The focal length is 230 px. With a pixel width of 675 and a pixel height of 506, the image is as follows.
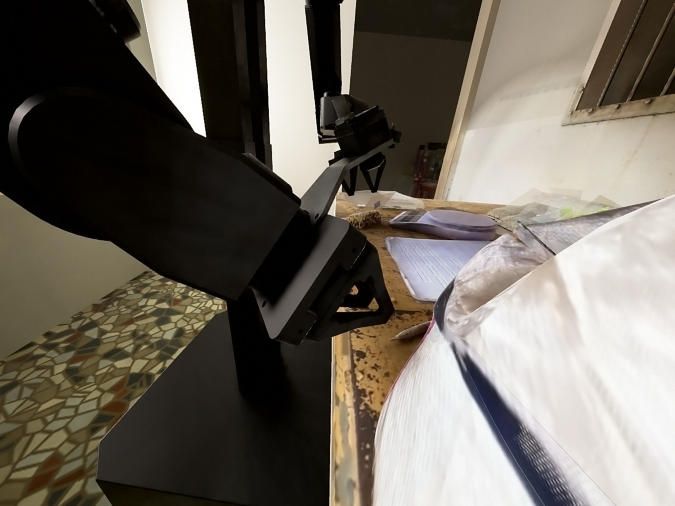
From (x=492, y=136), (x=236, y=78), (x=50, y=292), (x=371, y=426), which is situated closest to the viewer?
(x=371, y=426)

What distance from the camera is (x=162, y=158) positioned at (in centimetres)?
7.7

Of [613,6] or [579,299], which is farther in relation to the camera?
[613,6]

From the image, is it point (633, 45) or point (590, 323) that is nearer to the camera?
point (590, 323)

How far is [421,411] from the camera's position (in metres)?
0.119

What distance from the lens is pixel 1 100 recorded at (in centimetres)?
6.5

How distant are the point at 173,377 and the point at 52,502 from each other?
0.392 meters

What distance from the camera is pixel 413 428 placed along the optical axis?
0.117m

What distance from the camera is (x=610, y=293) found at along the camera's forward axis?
0.075 metres

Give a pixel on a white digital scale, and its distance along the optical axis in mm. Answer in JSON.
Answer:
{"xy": [435, 219], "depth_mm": 533}

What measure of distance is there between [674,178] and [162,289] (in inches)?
93.29

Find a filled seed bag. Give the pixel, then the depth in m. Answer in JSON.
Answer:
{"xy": [357, 221], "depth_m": 0.535}

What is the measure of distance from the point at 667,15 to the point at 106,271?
2922mm

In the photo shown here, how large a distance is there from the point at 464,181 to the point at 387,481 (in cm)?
209.5

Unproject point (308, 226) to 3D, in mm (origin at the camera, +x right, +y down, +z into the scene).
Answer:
(-16, -15, 128)

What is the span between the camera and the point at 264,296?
132 millimetres

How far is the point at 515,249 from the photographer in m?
0.186

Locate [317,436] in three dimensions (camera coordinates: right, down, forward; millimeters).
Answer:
(-51, 473, 594)

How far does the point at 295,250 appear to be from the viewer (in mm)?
120
